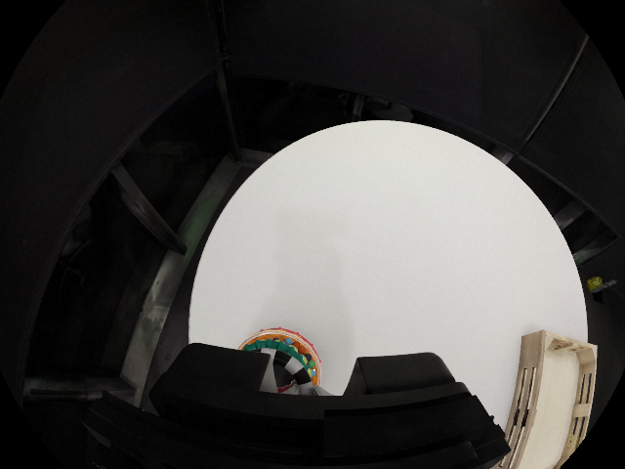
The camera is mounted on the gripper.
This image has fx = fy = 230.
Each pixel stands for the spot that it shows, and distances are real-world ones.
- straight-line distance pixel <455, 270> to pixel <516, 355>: 20.4 centimetres.
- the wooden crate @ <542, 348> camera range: 21.1 centimetres.
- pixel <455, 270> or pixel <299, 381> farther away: Pixel <455, 270>.
